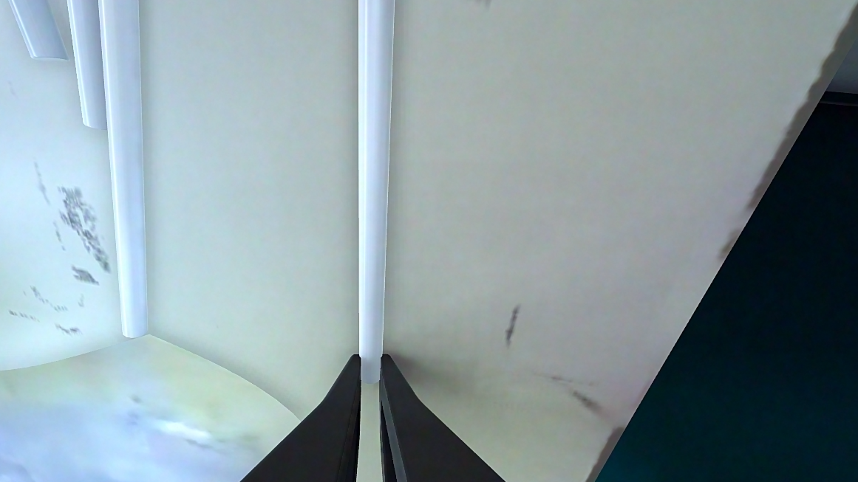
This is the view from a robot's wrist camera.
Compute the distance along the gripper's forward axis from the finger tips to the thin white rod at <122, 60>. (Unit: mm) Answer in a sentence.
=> The forward distance from the fingertips along the approach axis to the thin white rod at <122, 60> is 11 mm.
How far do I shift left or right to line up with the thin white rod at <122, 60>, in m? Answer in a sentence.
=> Seen from the wrist camera, the thin white rod at <122, 60> is offset from the fingertips by 0.061 m left.
